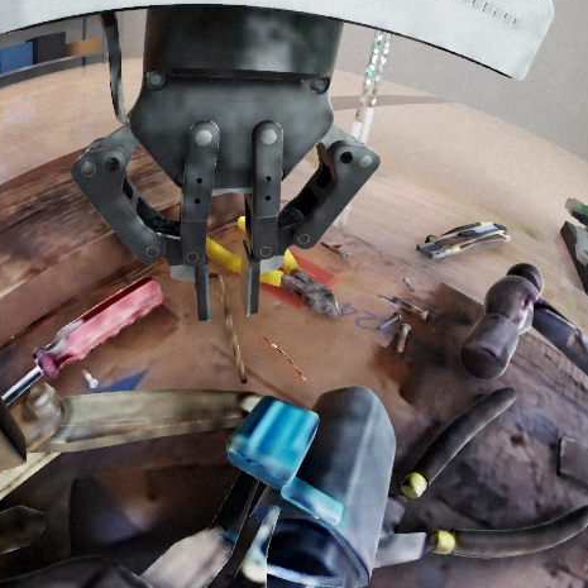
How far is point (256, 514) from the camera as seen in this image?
0.275 feet

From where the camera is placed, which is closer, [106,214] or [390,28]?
[390,28]

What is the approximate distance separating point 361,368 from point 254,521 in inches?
4.67

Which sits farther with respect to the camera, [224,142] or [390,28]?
[224,142]

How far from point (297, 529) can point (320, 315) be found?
0.505 ft

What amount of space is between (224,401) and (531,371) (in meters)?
0.201

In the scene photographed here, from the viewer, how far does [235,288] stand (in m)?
0.233

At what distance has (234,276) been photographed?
0.797ft

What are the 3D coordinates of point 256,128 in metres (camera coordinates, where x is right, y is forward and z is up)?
(-0.016, 0.133, 0.065)

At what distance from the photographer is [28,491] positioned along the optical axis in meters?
0.114

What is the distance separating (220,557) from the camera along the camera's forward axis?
0.093 meters

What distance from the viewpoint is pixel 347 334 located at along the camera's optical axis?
8.32 inches

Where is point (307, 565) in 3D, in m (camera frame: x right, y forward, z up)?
(0.002, 0.067, -0.062)

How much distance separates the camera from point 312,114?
138 millimetres

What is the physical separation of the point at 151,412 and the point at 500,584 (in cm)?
16.3

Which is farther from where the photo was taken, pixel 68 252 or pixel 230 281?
pixel 230 281

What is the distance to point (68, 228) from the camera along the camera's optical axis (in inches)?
7.72
